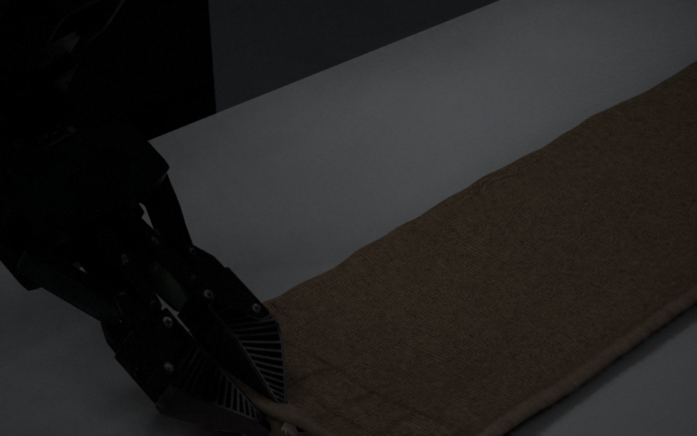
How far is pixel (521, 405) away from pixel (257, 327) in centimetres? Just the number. 13
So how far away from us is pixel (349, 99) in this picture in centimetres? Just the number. 137
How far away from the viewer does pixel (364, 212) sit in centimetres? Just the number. 121
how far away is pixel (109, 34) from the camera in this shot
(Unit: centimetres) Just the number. 177
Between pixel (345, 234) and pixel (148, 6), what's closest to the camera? pixel (345, 234)
